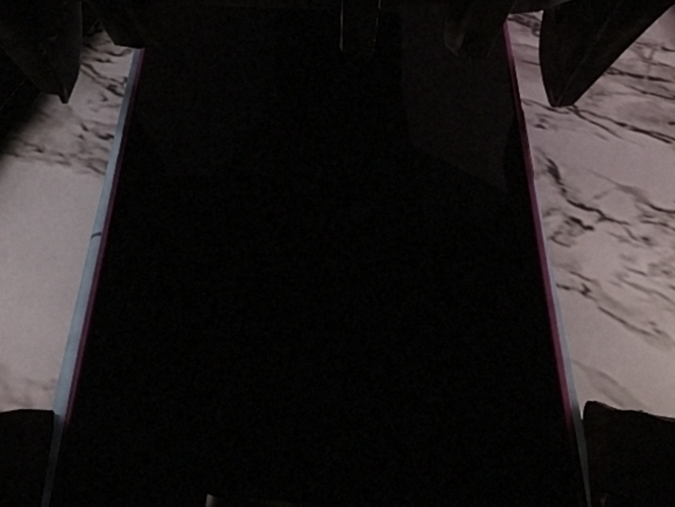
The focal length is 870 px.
What's the length of the vector from the surface at (450,399) to the surface at (92,416) (cm)?
5.0 cm
From the camera, how far is the surface at (89,174) (cm)?
24.8 cm
what is distance of the surface at (92,416) to the camera
Measure in cm.
12.1 cm
Judging by depth only, is the surface at (380,83) nearer to the viewer than the surface at (450,399)? Answer yes or no.
no
In this picture, how far from the camera is the surface at (575,153) (cm)?
26.1 cm
how far away is the surface at (98,192) from the camera in this shot
Measure in cm.
24.3 cm
Give me the range from the camera to the surface at (13,445). Measure in cm.
10.5 cm
